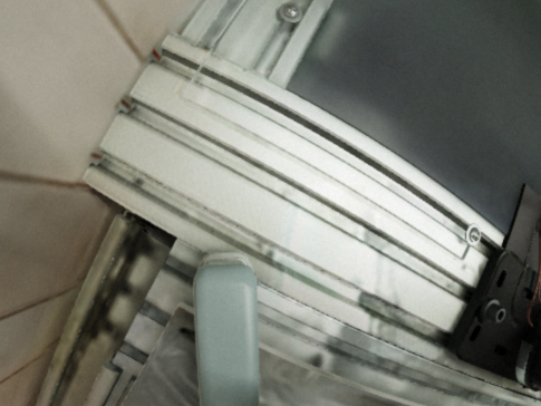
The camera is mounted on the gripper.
Of the pale blue stapler at 232,386 and pixel 472,141, the one nearer the lens is the pale blue stapler at 232,386.
Of pixel 327,330 and pixel 96,41, the one nearer the lens is pixel 96,41.
Of pixel 395,356 and pixel 330,40, the one nearer the lens is pixel 330,40.
Pixel 306,402 lies at roughly 6.1 inches from the camera.
In camera coordinates, pixel 529,78 has a depth of 6.7 inches.
